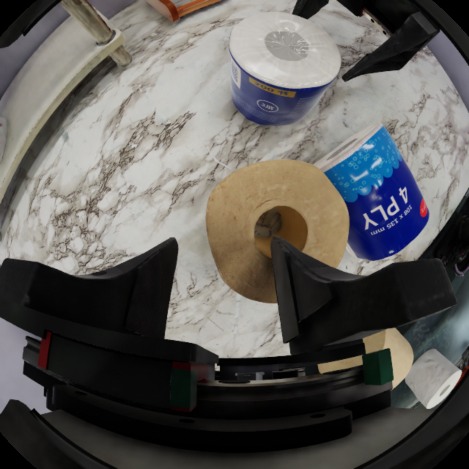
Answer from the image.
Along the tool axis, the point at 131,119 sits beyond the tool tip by 18.5cm.
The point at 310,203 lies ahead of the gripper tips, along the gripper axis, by 2.1cm.
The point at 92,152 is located 25.5cm from the end effector's fingertips.
